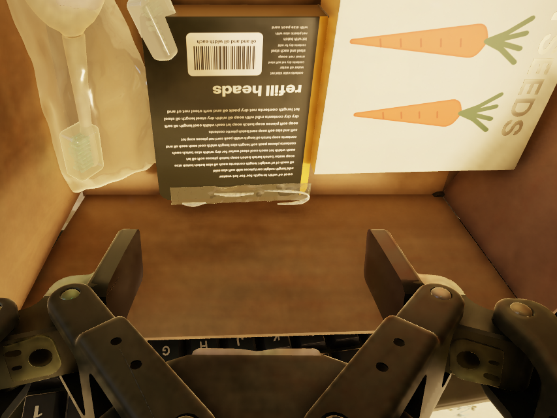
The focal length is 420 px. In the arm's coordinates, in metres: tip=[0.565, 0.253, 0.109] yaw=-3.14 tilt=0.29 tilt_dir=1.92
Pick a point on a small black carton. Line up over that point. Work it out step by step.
Small black carton: at (222, 96)
Where the gripper would land: (239, 157)
Error right in the image ≈ -0.008 m
Error up in the image ≈ 0.035 m
Image right, in the arm's axes = (cos(yaw), sin(yaw)) = (cos(-3.14), sin(-3.14)) = (-1.000, -0.002)
Image up, in the arm's axes = (-sin(yaw), cos(yaw)) = (0.002, -1.000)
Move = error right × image right + error up × image up = -0.008 × (-1.000, -0.002) + 0.035 × (0.002, -1.000) = (0.008, -0.035) m
Goal = tip + move = (0.565, 0.253) + (0.008, -0.035) = (0.573, 0.218) m
Length of the move = √(0.008² + (-0.035)²) = 0.036 m
Lined up to begin with (within 0.02 m)? 0.036 ≥ 0.02, so no
